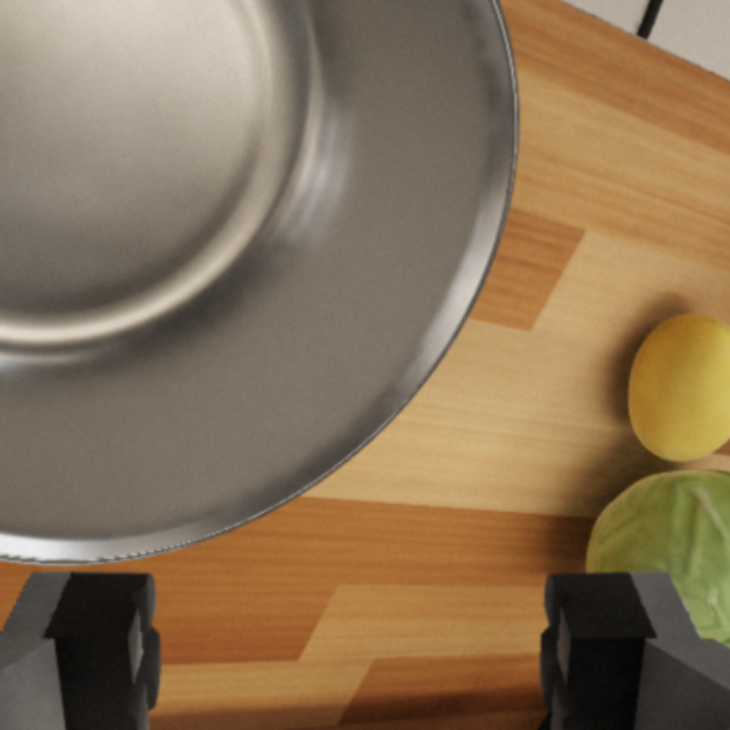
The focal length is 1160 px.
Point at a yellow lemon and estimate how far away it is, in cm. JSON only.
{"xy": [716, 370], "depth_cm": 31.7}
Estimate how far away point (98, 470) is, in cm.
22.5
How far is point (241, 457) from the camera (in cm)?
23.0
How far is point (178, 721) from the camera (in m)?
0.336
